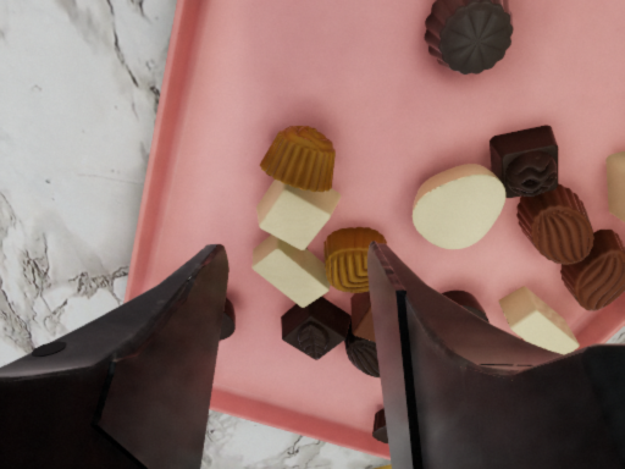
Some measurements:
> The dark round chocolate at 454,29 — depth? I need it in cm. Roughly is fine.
around 15 centimeters
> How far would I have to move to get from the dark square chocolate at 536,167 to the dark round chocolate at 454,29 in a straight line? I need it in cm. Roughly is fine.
around 6 centimeters
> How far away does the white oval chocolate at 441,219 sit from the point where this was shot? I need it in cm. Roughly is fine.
around 20 centimeters
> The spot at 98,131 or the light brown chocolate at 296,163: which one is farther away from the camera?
the spot at 98,131
